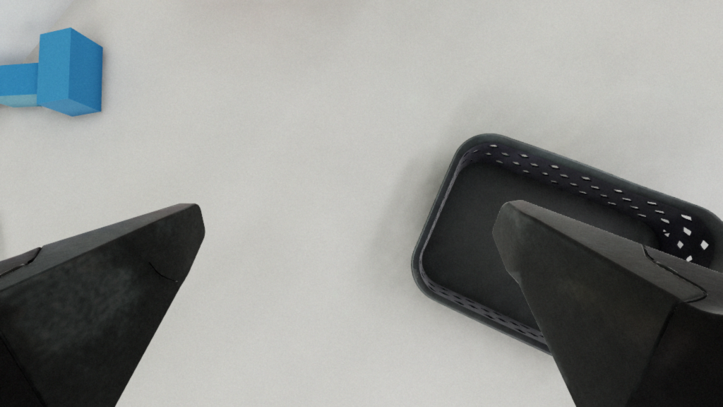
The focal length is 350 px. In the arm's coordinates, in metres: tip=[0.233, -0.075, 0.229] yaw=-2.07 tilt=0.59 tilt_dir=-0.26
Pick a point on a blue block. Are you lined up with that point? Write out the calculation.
Blue block: at (67, 57)
Going straight down, the gripper lands at: (398, 239)
Offset right in the image ≈ -0.349 m
Offset up in the image ≈ 0.193 m
Image right, in the arm's axes = (cos(yaw), sin(yaw)) = (cos(-2.07), sin(-2.07)) = (-0.479, -0.878)
Image up, in the arm's axes = (-sin(yaw), cos(yaw)) = (0.878, -0.479)
Move = offset right × image right + offset up × image up = -0.349 × (-0.479, -0.878) + 0.193 × (0.878, -0.479) = (0.337, 0.214) m
Target = tip + move = (0.233, -0.075) + (0.337, 0.214) = (0.570, 0.139) m
Distance to move = √(0.337² + 0.214²) = 0.399 m
Lined up (within 0.02 m)? 0.399 ≥ 0.02, so no
